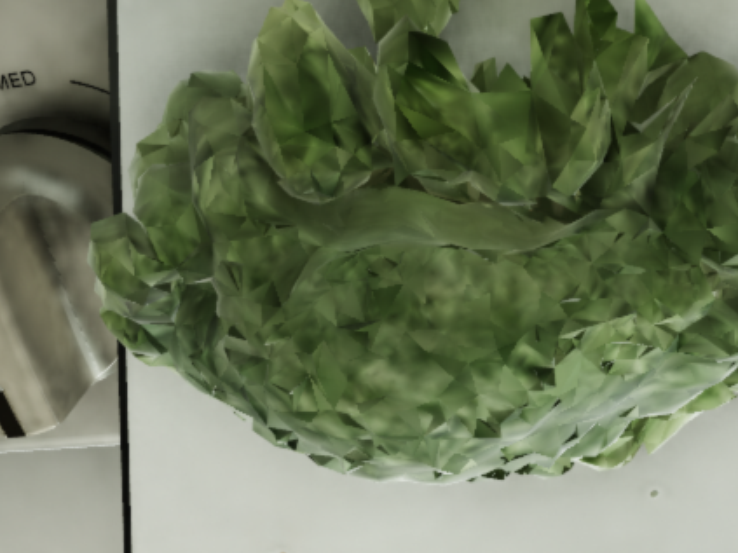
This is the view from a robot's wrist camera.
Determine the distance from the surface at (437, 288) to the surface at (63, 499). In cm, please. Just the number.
17.3
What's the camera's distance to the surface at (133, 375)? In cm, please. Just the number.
15.6
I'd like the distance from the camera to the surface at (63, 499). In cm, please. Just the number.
24.1
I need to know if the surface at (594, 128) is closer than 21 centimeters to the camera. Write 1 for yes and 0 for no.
1
